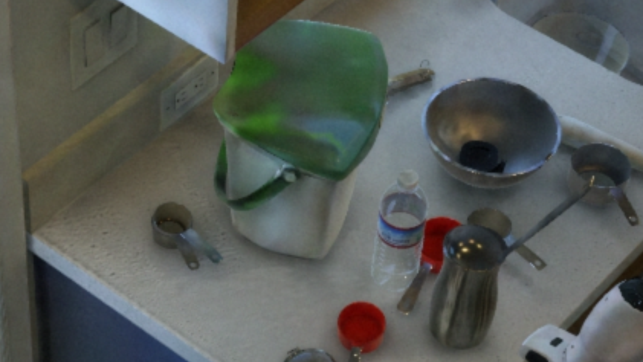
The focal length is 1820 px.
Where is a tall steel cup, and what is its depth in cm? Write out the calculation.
Position in the image: (463, 298)
Endpoints: (434, 284), (497, 298)
Apparent size = sqrt((497 - 434)^2 + (298 - 284)^2) = 65 px
Physical size: about 8.2 cm
Depth = focal length * physical size / apparent size = 1820 * 8.2 / 65 = 229.6 cm
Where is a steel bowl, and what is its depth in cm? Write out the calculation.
Position in the image: (480, 112)
Endpoints: (423, 132), (562, 132)
Apparent size = 562 - 423 = 139 px
Physical size: about 19.5 cm
Depth = focal length * physical size / apparent size = 1820 * 19.5 / 139 = 255.3 cm
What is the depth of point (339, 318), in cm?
235.9
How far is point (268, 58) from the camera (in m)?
2.382
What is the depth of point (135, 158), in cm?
259.1
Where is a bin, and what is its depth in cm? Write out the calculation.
Position in the image: (298, 84)
Endpoints: (247, 241), (332, 24)
Apparent size = sqrt((332 - 247)^2 + (241 - 24)^2) = 233 px
Physical size: about 31.2 cm
Depth = focal length * physical size / apparent size = 1820 * 31.2 / 233 = 243.7 cm
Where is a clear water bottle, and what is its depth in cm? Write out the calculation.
Position in the image: (400, 246)
Endpoints: (375, 234), (423, 241)
Apparent size = sqrt((423 - 375)^2 + (241 - 234)^2) = 49 px
Physical size: about 6.2 cm
Depth = focal length * physical size / apparent size = 1820 * 6.2 / 49 = 230.3 cm
